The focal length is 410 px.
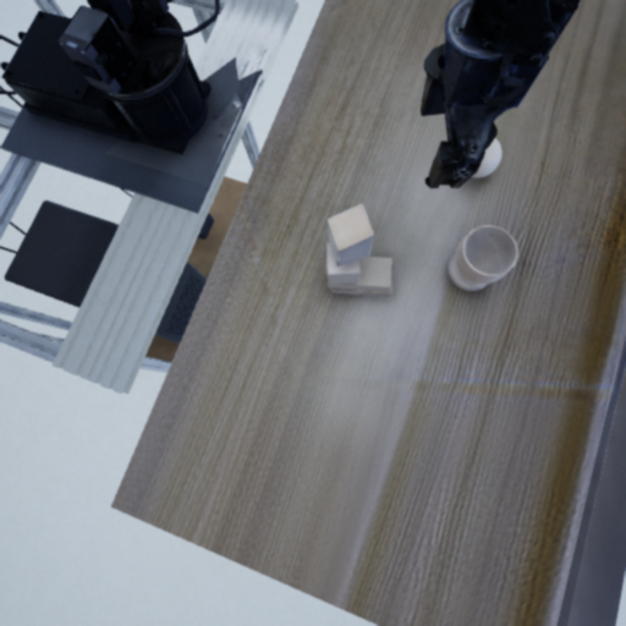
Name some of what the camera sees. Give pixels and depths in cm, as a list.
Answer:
- cup (479,258): 38.7 cm
- flat block (378,267): 38.6 cm

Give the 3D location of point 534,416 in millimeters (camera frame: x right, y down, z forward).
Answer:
(205, 95, 378)

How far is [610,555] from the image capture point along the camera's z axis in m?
0.34

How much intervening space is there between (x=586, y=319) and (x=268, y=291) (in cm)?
31.1

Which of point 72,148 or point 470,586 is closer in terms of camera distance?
point 470,586

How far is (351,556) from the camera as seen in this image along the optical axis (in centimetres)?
36.4

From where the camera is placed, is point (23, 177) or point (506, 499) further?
point (23, 177)

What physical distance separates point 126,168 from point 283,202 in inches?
6.93

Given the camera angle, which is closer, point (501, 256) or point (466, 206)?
point (501, 256)

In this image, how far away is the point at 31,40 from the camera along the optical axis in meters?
0.42

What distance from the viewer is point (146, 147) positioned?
1.476ft

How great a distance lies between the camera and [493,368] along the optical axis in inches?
15.33

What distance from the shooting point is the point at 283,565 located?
0.37 metres

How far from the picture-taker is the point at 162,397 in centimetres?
40.4

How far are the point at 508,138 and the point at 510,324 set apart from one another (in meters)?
0.20

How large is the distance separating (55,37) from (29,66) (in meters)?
0.04

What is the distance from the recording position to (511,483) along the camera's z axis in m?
0.37

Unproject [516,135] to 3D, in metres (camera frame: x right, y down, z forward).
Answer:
(0.217, -0.190, 0.437)
